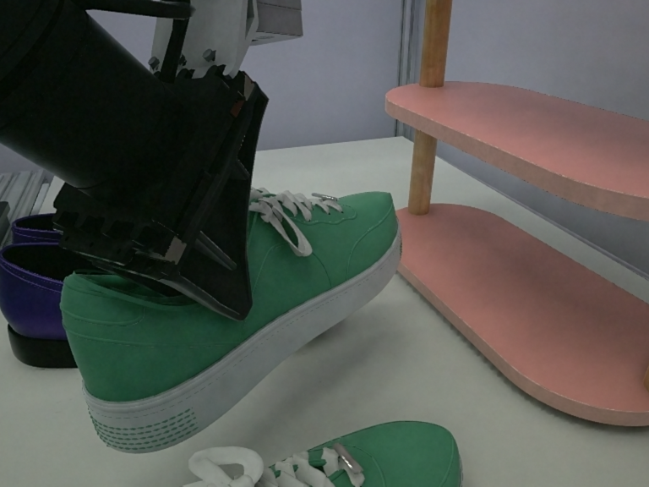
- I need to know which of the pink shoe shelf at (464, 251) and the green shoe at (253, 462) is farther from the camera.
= pink shoe shelf
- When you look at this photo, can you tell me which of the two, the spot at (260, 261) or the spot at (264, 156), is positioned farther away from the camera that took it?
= spot at (264, 156)
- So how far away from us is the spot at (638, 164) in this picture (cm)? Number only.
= 33.3
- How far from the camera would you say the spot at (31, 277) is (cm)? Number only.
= 40.3
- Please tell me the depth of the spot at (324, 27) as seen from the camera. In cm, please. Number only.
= 95.5
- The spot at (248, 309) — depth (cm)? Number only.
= 27.0
